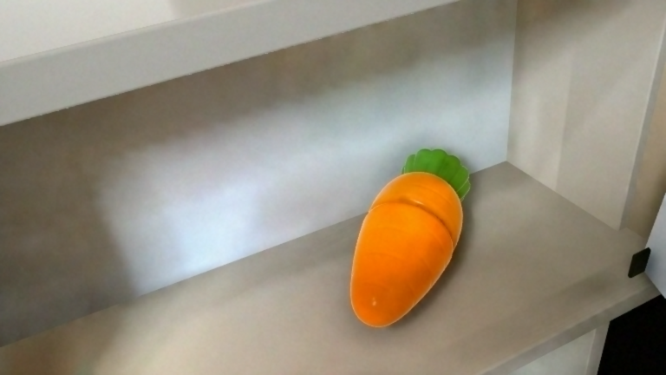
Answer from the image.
- Please report the distance between the lens and the spot at 343,342. Reply in plain English.
- Roughly 20.2cm from the viewpoint.
- Please report the distance between the lens and the spot at 487,103. Reply in plain English.
- Roughly 26.6cm from the viewpoint.
- Please report the distance between the lens and the spot at 649,42. Reply in plain English.
- Roughly 19.0cm from the viewpoint.
- Please report the distance between the lens and the toy carrot at 385,260. Reply in plain English.
- Roughly 19.0cm from the viewpoint.
- Please report the distance between the lens and the spot at 367,53. Reply in plain English.
- Roughly 22.5cm from the viewpoint.
